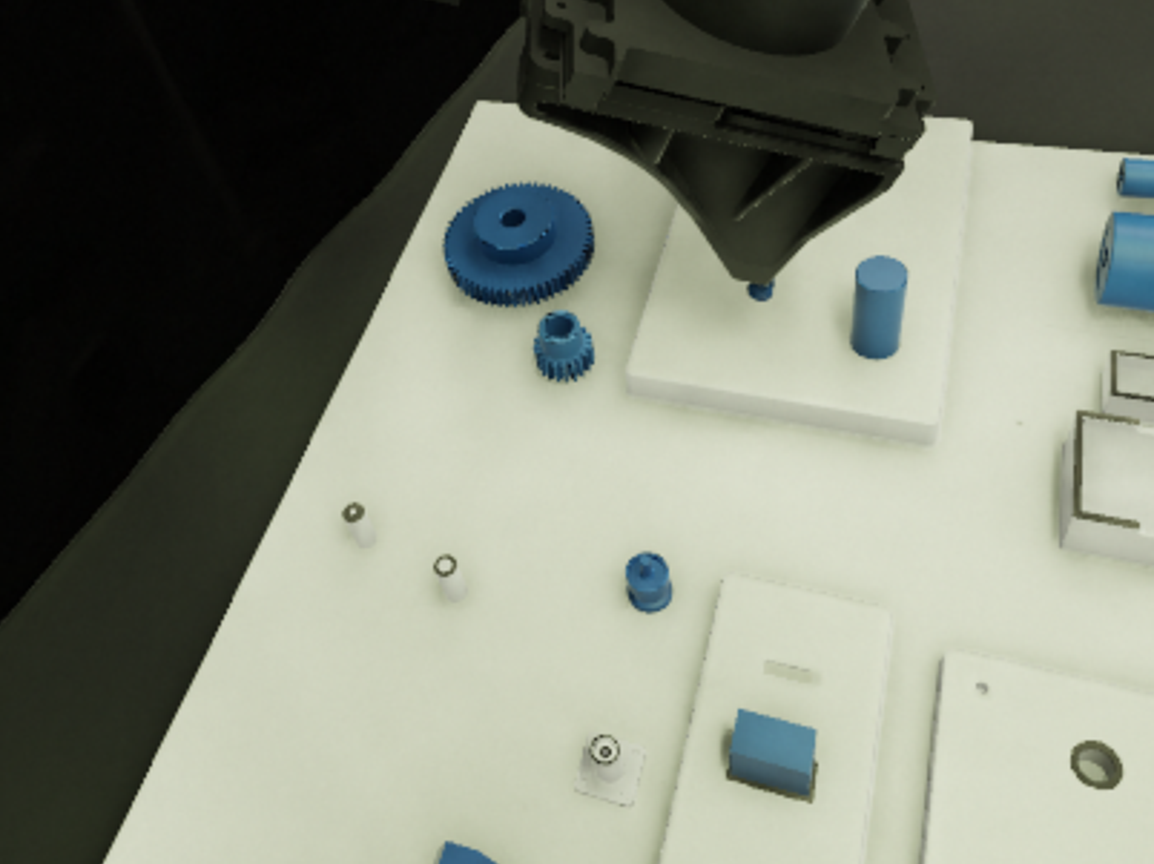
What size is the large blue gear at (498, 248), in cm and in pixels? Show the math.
Real size ≈ 6.2 cm
Opposite edges: (445, 259), (593, 229)
Size in pixels = √((593 - 445)² + (259 - 229)²) = 151 px
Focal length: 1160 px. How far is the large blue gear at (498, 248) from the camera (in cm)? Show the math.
Distance from the camera = focal length · real size / size in pixels = 1160 · 6.2 / 151 = 47.6 cm
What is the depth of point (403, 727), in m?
0.36
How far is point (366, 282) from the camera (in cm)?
49.1
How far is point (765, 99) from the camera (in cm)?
27.2
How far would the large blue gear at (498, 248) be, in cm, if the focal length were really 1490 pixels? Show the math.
Distance from the camera = focal length · real size / size in pixels = 1490 · 6.2 / 151 = 61.2 cm
